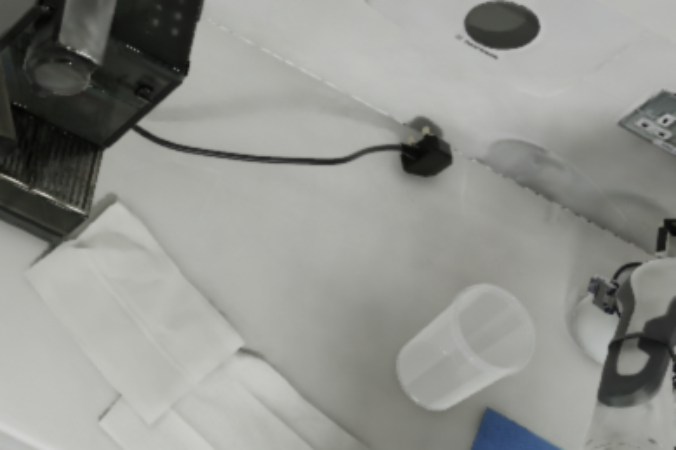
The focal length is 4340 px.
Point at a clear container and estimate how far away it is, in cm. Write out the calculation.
Position in the image: (496, 318)
Endpoints: (398, 378), (528, 311)
Size in the image = sqrt((528 - 398)^2 + (378 - 311)^2) = 146 px
Physical size ≈ 15.4 cm
Distance = focal length * physical size / size in the image = 4340 * 15.4 / 146 = 457.8 cm
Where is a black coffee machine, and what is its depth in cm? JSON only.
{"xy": [108, 39], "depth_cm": 421.4}
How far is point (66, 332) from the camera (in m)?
4.342
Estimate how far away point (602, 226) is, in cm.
474.7
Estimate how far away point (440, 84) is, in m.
4.608
